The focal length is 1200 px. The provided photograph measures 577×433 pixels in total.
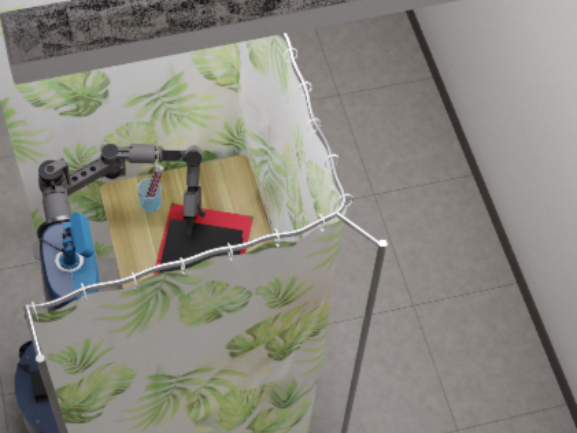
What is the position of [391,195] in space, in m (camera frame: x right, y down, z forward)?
(0.480, -0.099, 5.582)

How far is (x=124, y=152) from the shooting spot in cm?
434.2

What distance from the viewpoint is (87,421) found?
12.490 feet

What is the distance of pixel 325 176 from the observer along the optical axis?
139.72 inches

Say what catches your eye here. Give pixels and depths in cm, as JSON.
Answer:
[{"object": "blue pencil cup", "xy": [144, 203], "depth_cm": 456.7}]

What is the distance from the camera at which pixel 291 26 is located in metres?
2.74

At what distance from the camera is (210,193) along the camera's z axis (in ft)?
15.31

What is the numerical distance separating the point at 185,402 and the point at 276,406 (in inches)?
15.33

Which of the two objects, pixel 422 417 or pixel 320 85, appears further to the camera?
pixel 320 85

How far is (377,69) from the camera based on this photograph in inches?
235.37

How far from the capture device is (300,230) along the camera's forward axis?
10.703 feet

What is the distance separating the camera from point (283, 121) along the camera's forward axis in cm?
397.1

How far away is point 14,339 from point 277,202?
4.765ft

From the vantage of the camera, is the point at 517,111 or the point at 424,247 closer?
the point at 517,111

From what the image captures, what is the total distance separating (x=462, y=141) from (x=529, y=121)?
863 millimetres

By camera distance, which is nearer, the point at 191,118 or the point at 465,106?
the point at 191,118

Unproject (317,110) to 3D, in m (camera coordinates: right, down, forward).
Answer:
(0.140, -0.518, 5.828)

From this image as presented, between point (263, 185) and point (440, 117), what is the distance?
1.66 m
